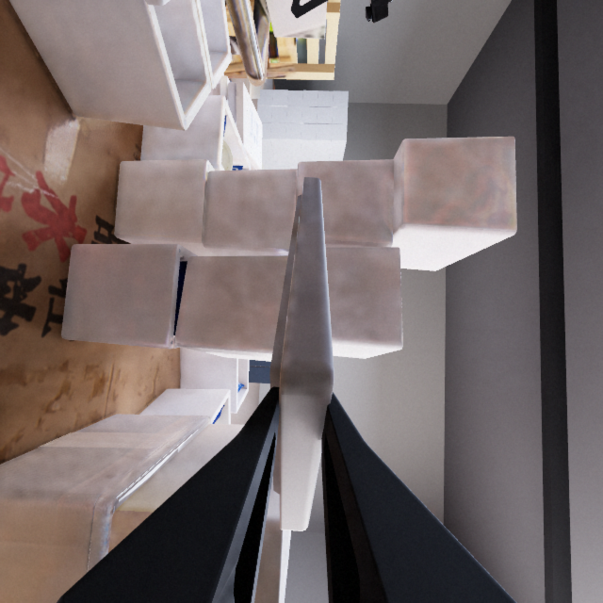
### Estimate, in the real 3D scene, the distance from pixel [270, 297] to pixel [56, 8]. In millimetres, please. Don't use digits.
Three hundred eighty-seven millimetres

### Estimate, in the real 3D scene, the distance from pixel [75, 268] to pixel [412, 151]. In millimetres, please. Don't use digits.
Five hundred four millimetres

### Estimate, in the real 3D scene, the distance from pixel [334, 432] to pixel [246, 114]. In millimetres, please. Don't use digits.
Eight hundred thirty-five millimetres

### Camera distance of pixel [194, 234]? In millimetres, please. Don't use digits.
Four hundred seventy-three millimetres

### So how far away from us is pixel [75, 268] in this picture? In millimetres, please. Don't use digits.
Three hundred ninety-five millimetres

### Estimate the camera's range to pixel [334, 432]. In millimetres, please. Don't use digits.
Seventy-seven millimetres

